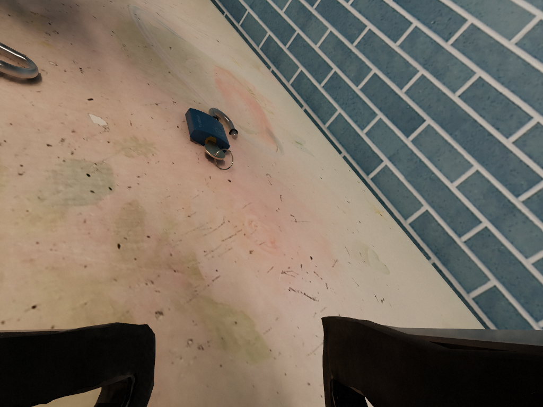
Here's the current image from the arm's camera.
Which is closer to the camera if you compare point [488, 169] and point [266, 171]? point [266, 171]
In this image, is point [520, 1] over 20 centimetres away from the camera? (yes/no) yes
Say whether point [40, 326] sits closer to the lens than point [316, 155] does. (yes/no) yes
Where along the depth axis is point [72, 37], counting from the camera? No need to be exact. 29 centimetres
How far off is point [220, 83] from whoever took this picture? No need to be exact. 44 centimetres
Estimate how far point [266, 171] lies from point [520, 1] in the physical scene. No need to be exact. 39 centimetres
